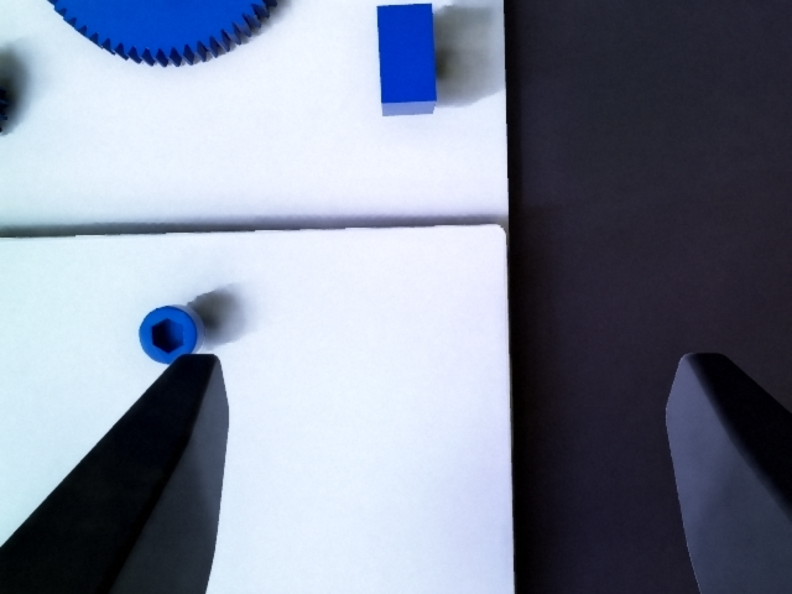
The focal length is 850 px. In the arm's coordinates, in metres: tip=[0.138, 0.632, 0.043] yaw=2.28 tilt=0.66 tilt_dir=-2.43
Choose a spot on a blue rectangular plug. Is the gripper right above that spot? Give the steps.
Blue rectangular plug: pixel (417, 93)
Spot straight below the gripper: (420, 323)
Error right in the image ≈ -0.001 m
Error up in the image ≈ 0.051 m
Image right, in the arm's axes = (cos(yaw), sin(yaw)) = (cos(2.28), sin(2.28)) = (-0.651, 0.759)
Image up, in the arm's axes = (-sin(yaw), cos(yaw)) = (-0.759, -0.651)
Move = error right × image right + error up × image up = -0.001 × (-0.651, 0.759) + 0.051 × (-0.759, -0.651) = (-0.038, -0.034) m
Target = tip + move = (0.138, 0.632) + (-0.038, -0.034) = (0.100, 0.598) m
Length of the move = √((-0.038)² + (-0.034)²) = 0.051 m
Lined up (within 0.02 m)? 0.051 ≥ 0.02, so no
